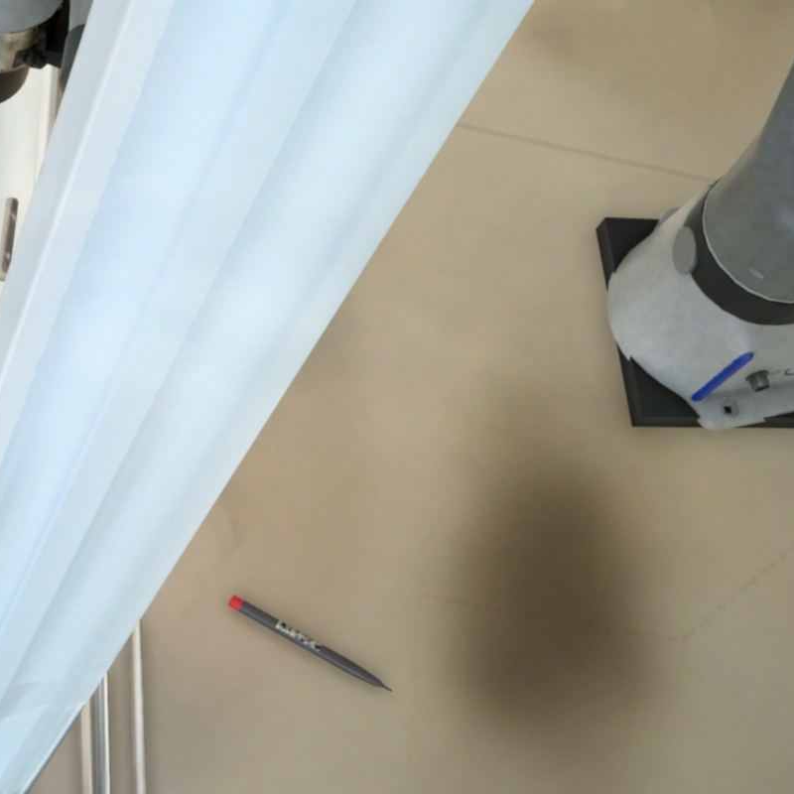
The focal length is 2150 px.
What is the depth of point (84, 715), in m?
1.417
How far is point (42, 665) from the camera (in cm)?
103.2
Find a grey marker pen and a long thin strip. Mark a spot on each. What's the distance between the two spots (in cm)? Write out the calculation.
Grey marker pen: at (289, 633), depth ≈ 147.6 cm
Long thin strip: at (140, 727), depth ≈ 142.3 cm
Offset in the image plane ≈ 11.4 cm
Depth offset = 147.6 - 142.3 = 5.3 cm
Straight-line distance = √(offset in the image plane² + depth offset²) = √(11.4² + 5.3²) = 12.6 cm
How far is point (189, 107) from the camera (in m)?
0.579
